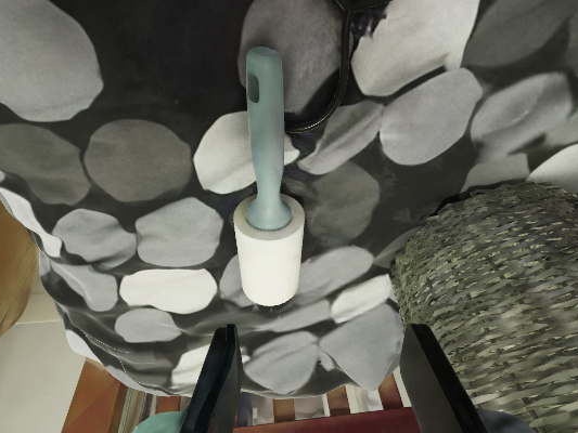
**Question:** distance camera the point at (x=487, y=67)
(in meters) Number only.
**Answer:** 0.234

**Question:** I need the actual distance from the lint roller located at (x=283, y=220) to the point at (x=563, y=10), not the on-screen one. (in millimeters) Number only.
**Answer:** 243

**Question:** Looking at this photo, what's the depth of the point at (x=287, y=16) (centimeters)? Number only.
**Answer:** 19.7

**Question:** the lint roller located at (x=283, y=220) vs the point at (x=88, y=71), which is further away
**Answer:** lint roller located at (x=283, y=220)

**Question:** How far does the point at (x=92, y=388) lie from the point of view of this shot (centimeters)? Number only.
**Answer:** 57.0

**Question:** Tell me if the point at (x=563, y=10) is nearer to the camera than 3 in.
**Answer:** no

